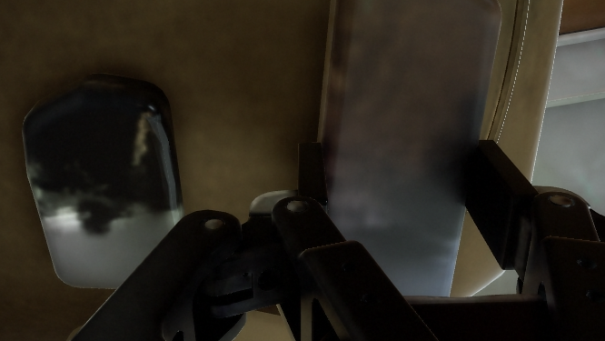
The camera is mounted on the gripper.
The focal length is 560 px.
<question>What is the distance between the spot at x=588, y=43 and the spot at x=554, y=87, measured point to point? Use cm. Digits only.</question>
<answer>15.6</answer>
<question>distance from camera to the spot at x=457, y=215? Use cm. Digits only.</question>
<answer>17.3</answer>
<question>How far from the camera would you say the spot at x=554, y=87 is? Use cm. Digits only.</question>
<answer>82.7</answer>
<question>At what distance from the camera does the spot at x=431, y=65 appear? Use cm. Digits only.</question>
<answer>14.2</answer>
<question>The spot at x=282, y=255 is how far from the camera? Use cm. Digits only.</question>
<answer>12.1</answer>
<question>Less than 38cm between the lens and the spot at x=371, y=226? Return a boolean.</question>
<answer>True</answer>
